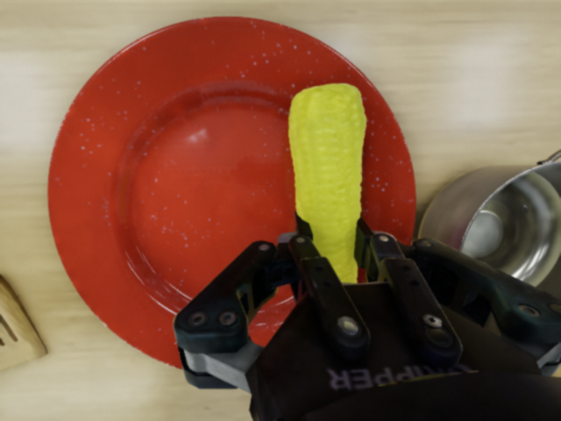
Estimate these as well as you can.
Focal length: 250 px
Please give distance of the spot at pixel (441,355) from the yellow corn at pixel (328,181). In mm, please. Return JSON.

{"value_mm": 91}

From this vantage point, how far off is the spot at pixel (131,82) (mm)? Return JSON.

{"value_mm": 166}

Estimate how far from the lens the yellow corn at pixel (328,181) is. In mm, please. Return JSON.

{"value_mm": 138}

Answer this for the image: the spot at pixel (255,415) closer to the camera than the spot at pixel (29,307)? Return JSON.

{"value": true}

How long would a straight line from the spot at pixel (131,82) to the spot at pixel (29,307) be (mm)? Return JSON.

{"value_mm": 203}

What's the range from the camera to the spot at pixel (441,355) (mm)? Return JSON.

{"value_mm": 67}

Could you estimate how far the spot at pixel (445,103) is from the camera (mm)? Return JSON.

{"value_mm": 194}

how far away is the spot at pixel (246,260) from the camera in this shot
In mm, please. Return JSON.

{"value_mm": 112}

